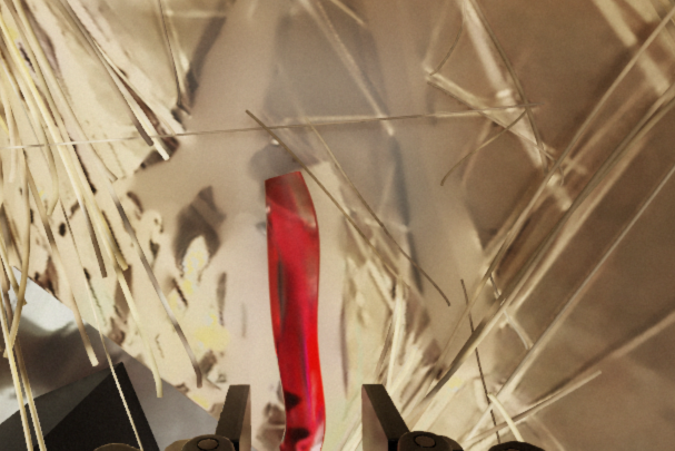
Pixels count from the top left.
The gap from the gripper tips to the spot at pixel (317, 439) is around 2.7 in.
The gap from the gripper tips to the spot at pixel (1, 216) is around 6.4 in.
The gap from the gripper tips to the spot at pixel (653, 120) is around 8.0 in.
